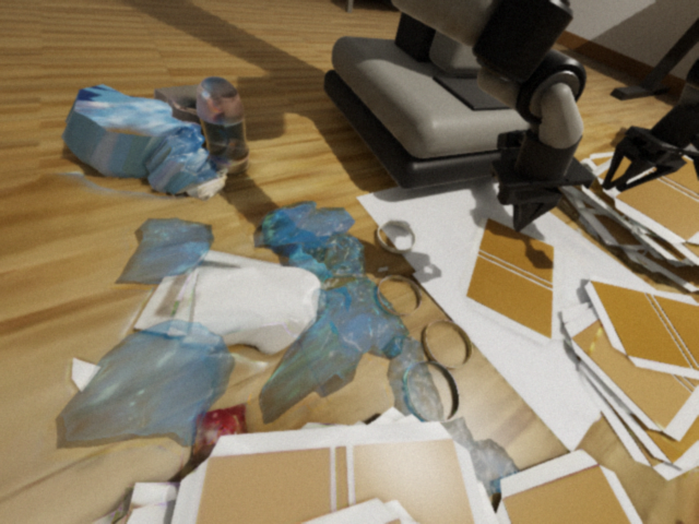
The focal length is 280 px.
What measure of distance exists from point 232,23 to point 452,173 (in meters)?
1.247

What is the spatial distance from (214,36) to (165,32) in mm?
165

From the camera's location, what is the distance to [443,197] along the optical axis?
69.2 cm

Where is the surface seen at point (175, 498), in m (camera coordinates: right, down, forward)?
(-0.167, 0.227, 0.270)

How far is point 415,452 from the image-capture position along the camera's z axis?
29.7cm

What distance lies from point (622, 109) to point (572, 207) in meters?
1.167

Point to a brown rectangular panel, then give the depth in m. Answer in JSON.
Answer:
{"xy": [664, 341], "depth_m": 0.504}

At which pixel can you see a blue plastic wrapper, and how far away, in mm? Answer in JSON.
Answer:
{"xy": [170, 380], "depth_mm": 332}

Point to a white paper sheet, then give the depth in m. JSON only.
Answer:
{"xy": [549, 366], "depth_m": 0.457}

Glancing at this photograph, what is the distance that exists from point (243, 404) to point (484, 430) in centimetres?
32.4

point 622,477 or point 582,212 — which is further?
point 582,212

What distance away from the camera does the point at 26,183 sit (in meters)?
0.504

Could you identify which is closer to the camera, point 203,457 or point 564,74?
point 564,74

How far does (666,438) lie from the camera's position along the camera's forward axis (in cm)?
40.9

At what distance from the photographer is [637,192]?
661mm

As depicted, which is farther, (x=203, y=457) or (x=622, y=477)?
(x=622, y=477)

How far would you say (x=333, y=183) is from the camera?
65.4 centimetres

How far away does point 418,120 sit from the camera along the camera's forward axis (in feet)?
1.738

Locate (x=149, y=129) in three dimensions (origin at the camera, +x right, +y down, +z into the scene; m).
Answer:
(-0.346, -0.229, 0.484)

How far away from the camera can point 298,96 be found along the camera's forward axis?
893 mm
